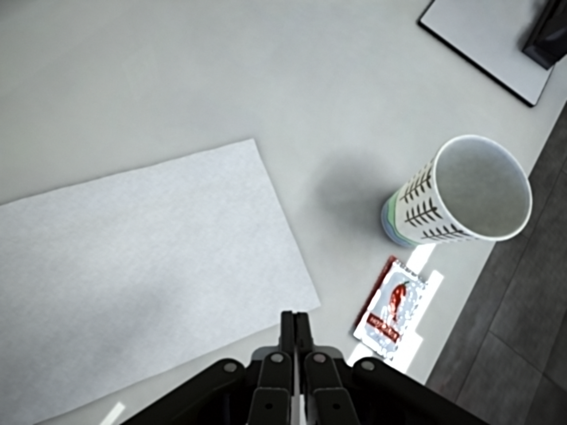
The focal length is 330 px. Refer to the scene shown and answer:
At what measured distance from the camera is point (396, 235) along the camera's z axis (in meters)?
0.341

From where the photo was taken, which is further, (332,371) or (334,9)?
(334,9)

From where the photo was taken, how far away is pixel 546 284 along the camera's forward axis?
145.1 centimetres

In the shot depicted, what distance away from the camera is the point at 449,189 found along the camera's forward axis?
1.101 ft

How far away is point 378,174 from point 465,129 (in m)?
0.146

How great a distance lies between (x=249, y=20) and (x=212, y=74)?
3.67 inches

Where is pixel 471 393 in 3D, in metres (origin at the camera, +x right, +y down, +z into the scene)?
(0.718, 0.694, 1.249)

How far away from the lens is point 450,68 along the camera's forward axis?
0.444 metres

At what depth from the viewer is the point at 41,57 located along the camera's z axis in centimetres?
33.4

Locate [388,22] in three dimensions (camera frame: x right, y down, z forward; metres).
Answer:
(0.143, -0.259, 0.445)

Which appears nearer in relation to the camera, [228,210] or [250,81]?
[228,210]

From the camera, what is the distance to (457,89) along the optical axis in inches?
17.16

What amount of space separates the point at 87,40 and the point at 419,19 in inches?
16.70

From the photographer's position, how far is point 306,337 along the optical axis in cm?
15.1

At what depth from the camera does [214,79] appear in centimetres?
36.7

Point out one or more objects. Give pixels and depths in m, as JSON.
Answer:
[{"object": "white packet", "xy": [384, 314], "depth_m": 0.322}, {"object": "patterned paper coffee cup", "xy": [484, 192], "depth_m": 0.305}]

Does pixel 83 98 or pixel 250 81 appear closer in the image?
pixel 83 98

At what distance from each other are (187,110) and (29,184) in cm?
16.2
